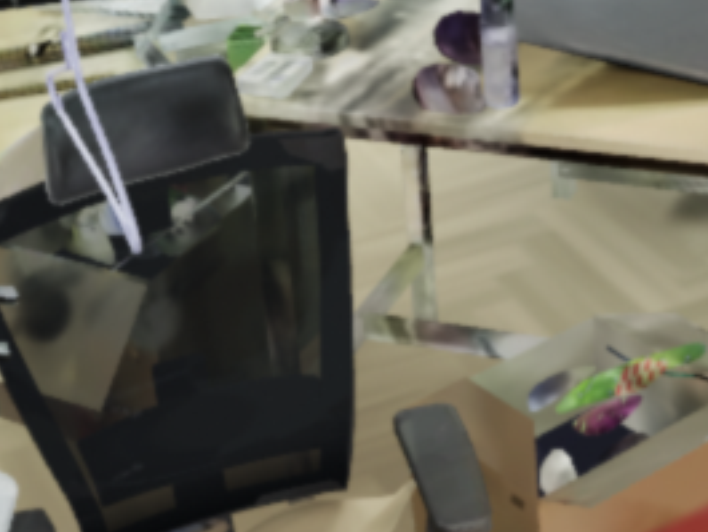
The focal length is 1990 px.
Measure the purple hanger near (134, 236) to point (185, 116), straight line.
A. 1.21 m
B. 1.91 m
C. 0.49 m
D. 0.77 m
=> D
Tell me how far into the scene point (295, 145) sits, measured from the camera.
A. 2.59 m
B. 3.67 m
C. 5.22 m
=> A
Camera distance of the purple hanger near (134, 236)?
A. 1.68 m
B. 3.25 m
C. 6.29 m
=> A
